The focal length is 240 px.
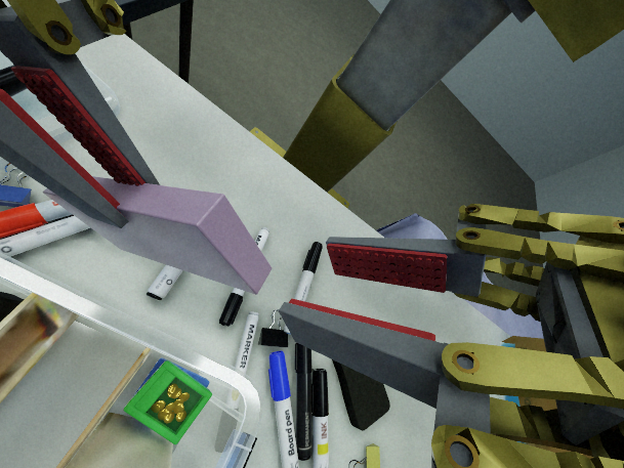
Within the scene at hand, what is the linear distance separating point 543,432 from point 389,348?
4.7cm

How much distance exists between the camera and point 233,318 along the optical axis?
0.912 ft

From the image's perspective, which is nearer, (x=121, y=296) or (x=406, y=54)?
(x=121, y=296)

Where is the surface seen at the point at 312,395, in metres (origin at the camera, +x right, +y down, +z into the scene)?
(0.000, 0.196, 0.292)

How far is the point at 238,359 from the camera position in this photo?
0.271 m

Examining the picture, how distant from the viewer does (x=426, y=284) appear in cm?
11.1

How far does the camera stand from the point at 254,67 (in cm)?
149.4

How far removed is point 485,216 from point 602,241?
3.5 centimetres

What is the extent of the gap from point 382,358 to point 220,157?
35.4 centimetres

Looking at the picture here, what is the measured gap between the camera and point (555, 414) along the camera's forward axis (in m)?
0.069

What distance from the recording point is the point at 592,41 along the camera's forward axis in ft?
0.855

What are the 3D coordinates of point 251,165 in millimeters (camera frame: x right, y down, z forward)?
(-92, -105, 377)

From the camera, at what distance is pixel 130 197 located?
0.115 metres

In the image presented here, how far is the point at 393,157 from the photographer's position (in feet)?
6.151

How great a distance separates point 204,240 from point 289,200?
0.296 metres

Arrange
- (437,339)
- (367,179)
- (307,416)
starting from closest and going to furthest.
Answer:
(307,416) → (437,339) → (367,179)

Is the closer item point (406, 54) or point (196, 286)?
point (196, 286)

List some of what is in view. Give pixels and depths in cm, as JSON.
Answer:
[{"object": "black marker", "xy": [304, 415], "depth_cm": 27.6}, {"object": "green square box", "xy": [165, 407], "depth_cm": 21.0}, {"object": "black binder clip", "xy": [275, 339], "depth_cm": 29.6}]
